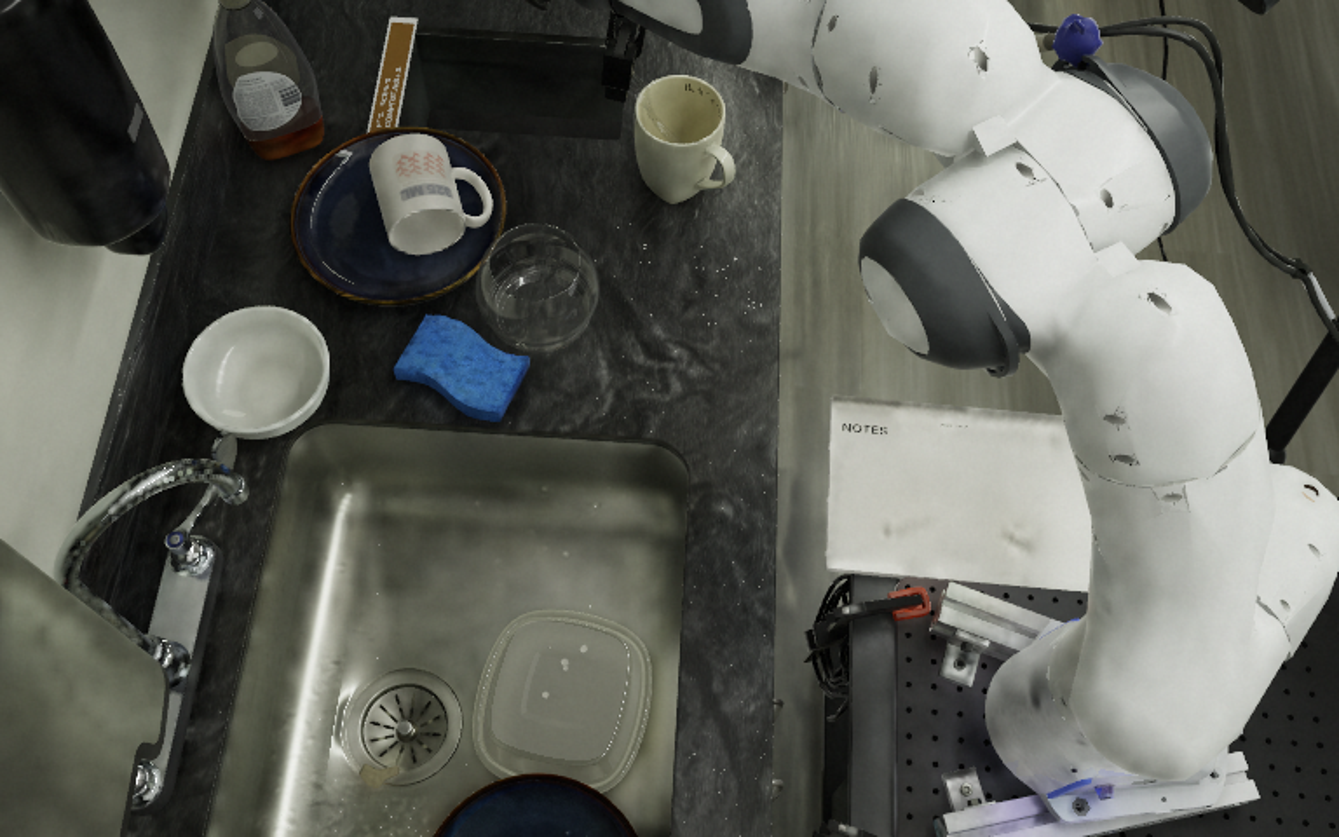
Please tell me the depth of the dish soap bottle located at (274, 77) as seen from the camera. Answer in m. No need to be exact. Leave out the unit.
1.3
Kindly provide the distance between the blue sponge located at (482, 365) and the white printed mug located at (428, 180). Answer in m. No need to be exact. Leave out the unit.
0.2
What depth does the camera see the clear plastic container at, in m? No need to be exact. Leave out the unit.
1.2
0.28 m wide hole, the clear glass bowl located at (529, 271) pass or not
yes
